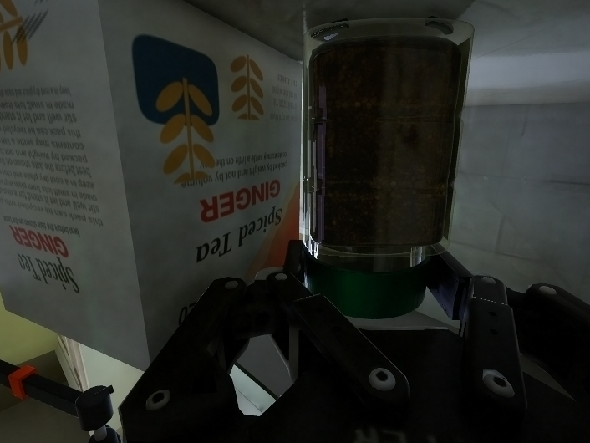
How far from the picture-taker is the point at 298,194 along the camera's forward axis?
0.680 ft

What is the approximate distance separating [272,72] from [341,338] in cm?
13.4

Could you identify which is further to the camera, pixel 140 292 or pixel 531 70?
pixel 531 70

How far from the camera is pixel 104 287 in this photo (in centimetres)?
10.8

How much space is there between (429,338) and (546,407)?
28 mm

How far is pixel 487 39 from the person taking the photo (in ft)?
0.42

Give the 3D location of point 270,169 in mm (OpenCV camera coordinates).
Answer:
(-13, -29, 167)

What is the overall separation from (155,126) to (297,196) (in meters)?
0.12

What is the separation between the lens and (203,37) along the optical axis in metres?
0.11

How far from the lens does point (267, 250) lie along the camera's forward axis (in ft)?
0.58

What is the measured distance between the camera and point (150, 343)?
0.351 feet

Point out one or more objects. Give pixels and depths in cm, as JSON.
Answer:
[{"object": "coffee jar", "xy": [360, 111], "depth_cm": 10.5}]

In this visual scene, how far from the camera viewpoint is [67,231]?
10.9cm

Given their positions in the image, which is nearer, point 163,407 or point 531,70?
point 163,407

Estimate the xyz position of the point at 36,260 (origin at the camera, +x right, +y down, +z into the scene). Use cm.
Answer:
(-10.3, 1.5, 12.3)

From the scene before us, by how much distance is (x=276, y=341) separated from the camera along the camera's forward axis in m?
0.12

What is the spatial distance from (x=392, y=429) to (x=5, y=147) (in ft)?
0.49

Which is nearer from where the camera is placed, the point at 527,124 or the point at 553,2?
the point at 553,2
